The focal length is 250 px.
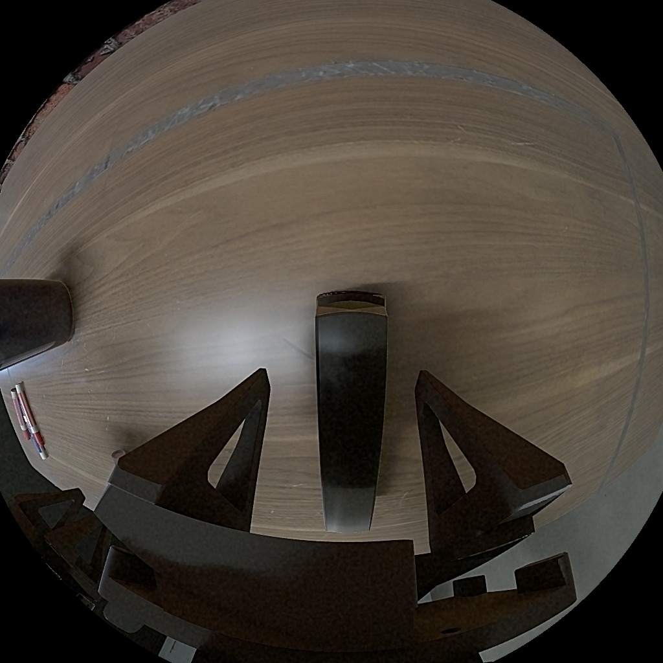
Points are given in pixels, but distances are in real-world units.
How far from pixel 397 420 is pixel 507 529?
4.38 inches

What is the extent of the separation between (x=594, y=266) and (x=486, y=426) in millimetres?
200

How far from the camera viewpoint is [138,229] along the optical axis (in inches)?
5.54

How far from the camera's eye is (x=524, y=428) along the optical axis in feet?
0.49

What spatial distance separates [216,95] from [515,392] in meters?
0.32

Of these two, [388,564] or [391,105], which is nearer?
[388,564]

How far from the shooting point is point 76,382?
172 mm

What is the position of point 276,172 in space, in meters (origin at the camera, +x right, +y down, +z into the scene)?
(-0.034, -0.097, 0.131)

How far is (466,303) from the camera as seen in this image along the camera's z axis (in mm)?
138

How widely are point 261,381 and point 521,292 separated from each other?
165 mm

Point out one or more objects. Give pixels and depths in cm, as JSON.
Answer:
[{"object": "black stapler", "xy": [351, 364], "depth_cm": 9.7}]

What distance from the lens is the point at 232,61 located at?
111 mm

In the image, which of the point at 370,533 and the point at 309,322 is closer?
the point at 309,322

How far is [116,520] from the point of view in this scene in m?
0.03

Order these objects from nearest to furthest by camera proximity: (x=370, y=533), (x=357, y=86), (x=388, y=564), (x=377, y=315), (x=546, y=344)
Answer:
(x=388, y=564) < (x=377, y=315) < (x=357, y=86) < (x=546, y=344) < (x=370, y=533)

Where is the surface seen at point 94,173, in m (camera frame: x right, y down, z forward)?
(-0.228, -0.153, 0.132)

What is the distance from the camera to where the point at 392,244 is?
0.443ft

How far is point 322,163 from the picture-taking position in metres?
0.13
